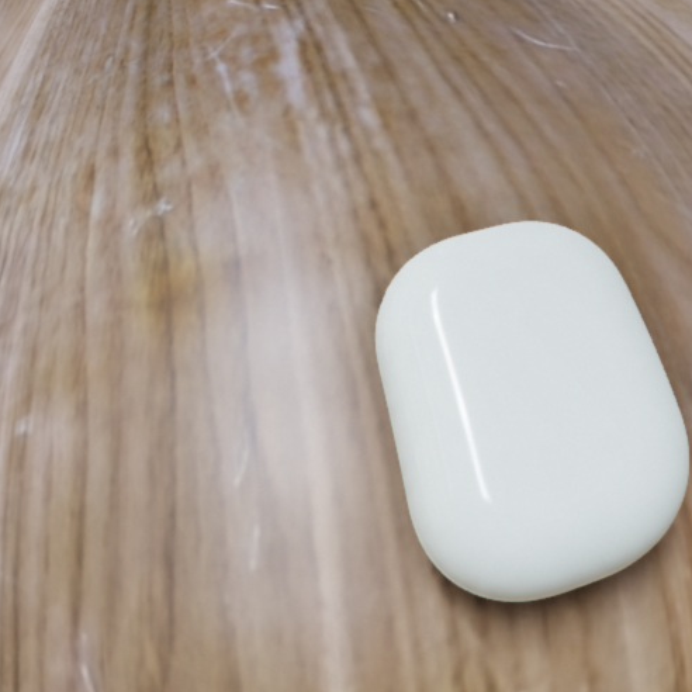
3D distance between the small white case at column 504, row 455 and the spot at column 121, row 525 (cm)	6.9
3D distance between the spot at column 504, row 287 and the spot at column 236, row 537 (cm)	6.0
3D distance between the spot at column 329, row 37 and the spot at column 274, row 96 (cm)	3.2
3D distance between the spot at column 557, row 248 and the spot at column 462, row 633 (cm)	6.3
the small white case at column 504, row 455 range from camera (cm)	6.8
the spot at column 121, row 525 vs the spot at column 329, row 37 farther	spot at column 329, row 37
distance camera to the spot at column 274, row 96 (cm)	13.6
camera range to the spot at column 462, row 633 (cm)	7.8
